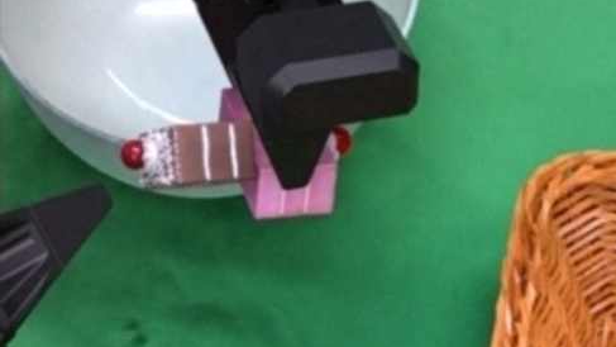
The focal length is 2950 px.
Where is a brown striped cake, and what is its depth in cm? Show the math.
Pixel: (184, 169)
Endpoints: (185, 124), (189, 187)
Apparent size = √((189 - 185)² + (187 - 124)²) = 63 px
Physical size ≈ 2.5 cm
Distance = focal length × physical size / apparent size = 2950 × 2.5 / 63 = 117.1 cm
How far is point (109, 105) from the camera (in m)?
1.40
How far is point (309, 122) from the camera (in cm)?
110.0
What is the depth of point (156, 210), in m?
1.38
